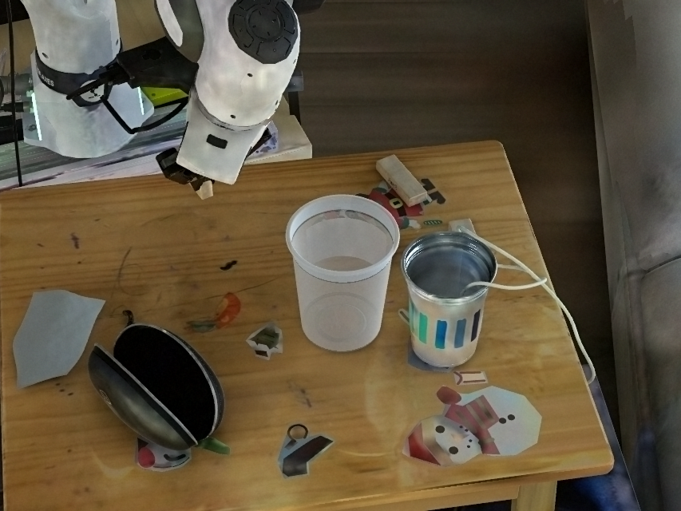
Quick one: depth of the black case near x=166, y=391?
~1.67 m
Quick one: depth of the white cable near x=542, y=281?
~1.66 m
Quick one: depth of the grey sheet near x=51, y=342?
~1.70 m
